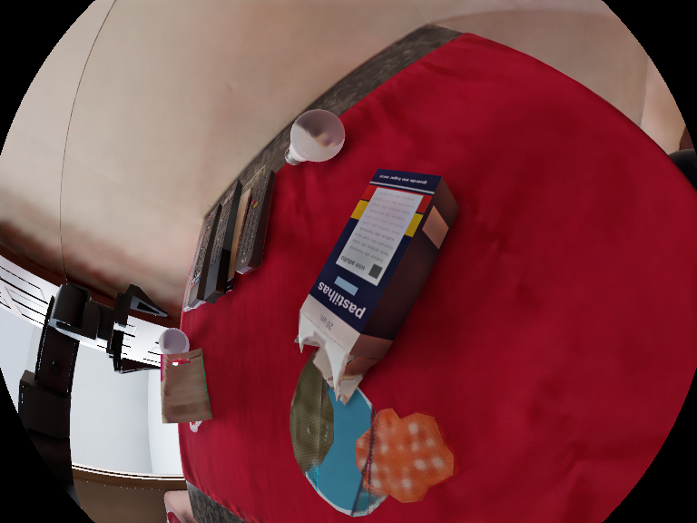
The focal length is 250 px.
[INFO] range to the point at (564, 351) (m): 0.083
[INFO] the point at (454, 49) range from camera (m): 0.211
[INFO] straight-line distance the white light bulb @ (324, 130) to the point at (456, 212) (m): 0.157
[INFO] range to the point at (359, 231) (m): 0.149
[INFO] viewer distance to the point at (456, 212) (m): 0.149
[INFO] the short black remote @ (255, 241) depth from viewpoint (m): 0.278
